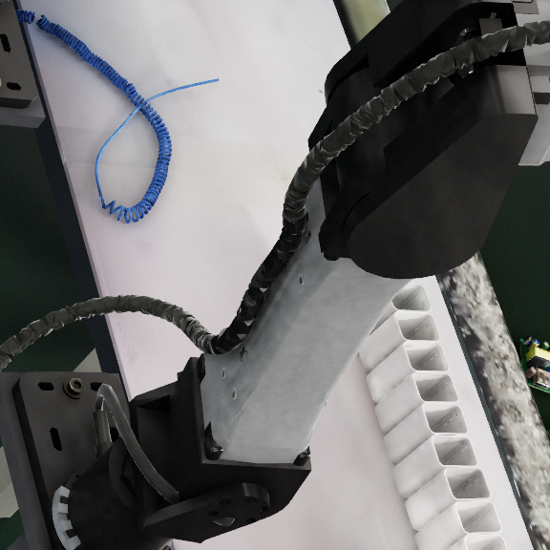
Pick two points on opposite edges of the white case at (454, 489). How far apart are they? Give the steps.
Actual size ≈ 5.9 cm
Opposite edges: (406, 511), (485, 476)
Size in the image = √((485 - 406)² + (511 - 476)²) = 86 px
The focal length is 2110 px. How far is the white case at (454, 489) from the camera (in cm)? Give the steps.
Depth = focal length · actual size / size in the image = 2110 · 5.9 / 86 = 144.8 cm
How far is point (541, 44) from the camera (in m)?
0.887
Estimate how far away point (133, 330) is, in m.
1.395
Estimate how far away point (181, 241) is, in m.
1.465
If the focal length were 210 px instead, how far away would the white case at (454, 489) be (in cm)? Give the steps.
Depth = focal length · actual size / size in the image = 210 · 5.9 / 86 = 14.4 cm
